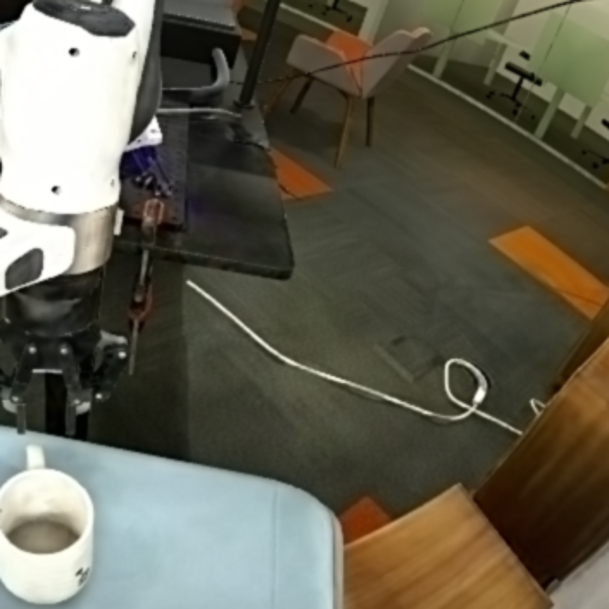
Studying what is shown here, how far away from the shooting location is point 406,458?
1.608m

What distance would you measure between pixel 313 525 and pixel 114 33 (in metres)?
0.491

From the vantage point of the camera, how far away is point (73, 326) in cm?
40.9

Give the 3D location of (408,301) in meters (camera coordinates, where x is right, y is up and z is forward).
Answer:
(0.402, 0.016, 2.261)

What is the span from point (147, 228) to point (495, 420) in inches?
60.09

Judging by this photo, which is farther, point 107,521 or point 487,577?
point 487,577

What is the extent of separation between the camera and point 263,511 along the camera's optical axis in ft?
1.990

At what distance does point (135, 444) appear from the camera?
1.347 meters

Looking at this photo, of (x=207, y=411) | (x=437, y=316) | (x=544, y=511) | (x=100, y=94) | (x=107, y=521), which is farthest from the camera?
(x=437, y=316)

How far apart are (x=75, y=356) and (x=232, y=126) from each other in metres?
0.747

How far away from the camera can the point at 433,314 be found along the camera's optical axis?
2.247 metres

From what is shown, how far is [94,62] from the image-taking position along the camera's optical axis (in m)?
0.311

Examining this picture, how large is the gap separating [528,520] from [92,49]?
1.367 m

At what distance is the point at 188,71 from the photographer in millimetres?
1295

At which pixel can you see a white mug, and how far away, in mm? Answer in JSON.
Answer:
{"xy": [49, 573], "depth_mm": 418}

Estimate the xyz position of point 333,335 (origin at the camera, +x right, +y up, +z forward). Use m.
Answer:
(0.097, -0.102, 1.936)

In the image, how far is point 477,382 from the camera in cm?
199.7

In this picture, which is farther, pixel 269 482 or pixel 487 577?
pixel 487 577
